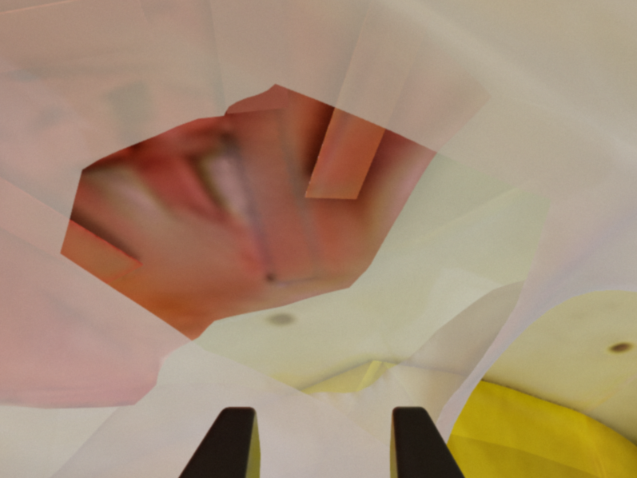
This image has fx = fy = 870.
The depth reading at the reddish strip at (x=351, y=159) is 0.15 m.
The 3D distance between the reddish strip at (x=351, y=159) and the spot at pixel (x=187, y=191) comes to 0.03 m.
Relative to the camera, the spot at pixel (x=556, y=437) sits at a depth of 0.27 m.
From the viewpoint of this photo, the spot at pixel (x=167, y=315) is 0.19 m away.
